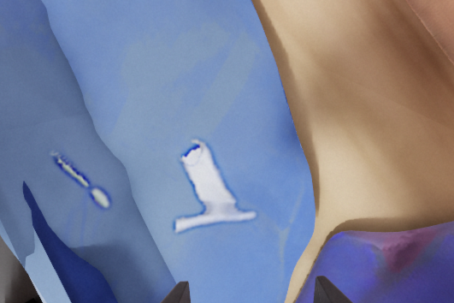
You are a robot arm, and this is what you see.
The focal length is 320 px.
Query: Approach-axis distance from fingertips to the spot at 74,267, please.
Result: 3 inches
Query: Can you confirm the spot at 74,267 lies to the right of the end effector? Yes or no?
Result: No
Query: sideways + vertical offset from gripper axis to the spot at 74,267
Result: Left by 4 inches and down by 2 inches
